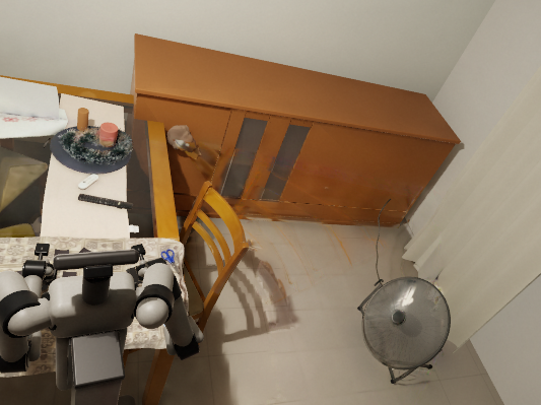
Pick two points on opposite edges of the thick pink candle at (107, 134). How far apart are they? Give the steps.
Actual span ≈ 12.2 cm
Endpoints: (106, 147), (110, 122)
Apparent span = √((110 - 106)² + (147 - 122)²) = 25 px
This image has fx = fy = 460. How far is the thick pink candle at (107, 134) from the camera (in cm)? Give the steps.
Depth = focal length × actual span / apparent span = 460 × 12.2 / 25 = 224.5 cm
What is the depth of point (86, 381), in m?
1.057
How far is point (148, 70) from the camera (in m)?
2.556
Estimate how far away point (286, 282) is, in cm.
306.4
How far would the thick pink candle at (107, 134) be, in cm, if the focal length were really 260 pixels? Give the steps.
Depth = focal length × actual span / apparent span = 260 × 12.2 / 25 = 126.9 cm
